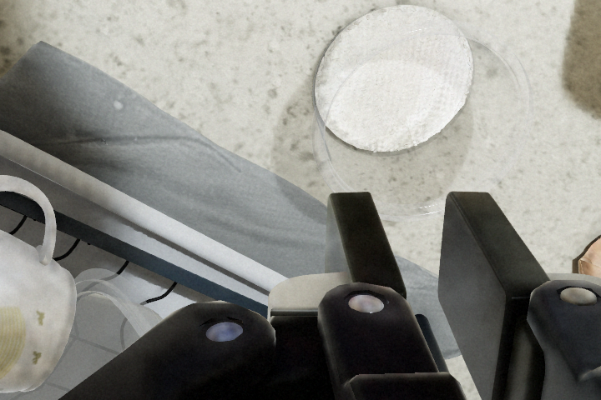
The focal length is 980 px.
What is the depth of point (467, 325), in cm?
15.5
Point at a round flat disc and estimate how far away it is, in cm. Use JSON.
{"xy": [366, 90], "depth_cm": 66.0}
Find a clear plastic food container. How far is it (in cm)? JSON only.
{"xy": [468, 157], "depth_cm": 65.1}
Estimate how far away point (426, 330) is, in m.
0.759
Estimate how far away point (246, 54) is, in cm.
64.6
